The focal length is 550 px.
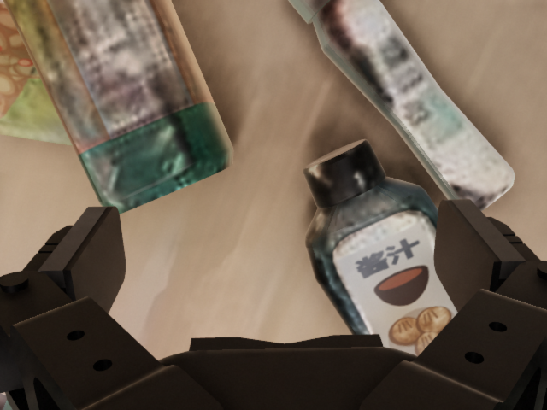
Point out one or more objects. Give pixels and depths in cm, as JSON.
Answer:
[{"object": "brown tea bottle", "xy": [158, 118], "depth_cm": 21.9}, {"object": "small slender white container", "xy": [360, 32], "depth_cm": 24.4}]

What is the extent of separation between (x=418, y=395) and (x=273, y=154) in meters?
0.225

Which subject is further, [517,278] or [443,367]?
[517,278]

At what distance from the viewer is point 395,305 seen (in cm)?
25.1

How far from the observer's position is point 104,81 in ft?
0.713

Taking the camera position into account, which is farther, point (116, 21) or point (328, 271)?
point (328, 271)

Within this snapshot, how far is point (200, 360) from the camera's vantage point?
3.30 inches

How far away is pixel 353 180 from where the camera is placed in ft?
0.803

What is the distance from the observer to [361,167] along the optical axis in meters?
0.246

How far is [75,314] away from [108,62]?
6.05 inches

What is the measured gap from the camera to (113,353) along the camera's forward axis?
0.250 ft

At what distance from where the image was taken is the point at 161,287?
0.296 meters

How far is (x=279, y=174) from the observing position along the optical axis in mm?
284

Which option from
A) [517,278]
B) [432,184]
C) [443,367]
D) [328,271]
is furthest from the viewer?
[432,184]

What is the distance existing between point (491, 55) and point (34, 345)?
0.845 feet

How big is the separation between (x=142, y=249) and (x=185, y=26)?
0.117 metres

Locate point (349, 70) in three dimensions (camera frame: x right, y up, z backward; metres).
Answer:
(0.035, 0.062, -0.253)

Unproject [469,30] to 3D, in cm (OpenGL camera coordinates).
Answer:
(9.6, 8.6, -27.0)
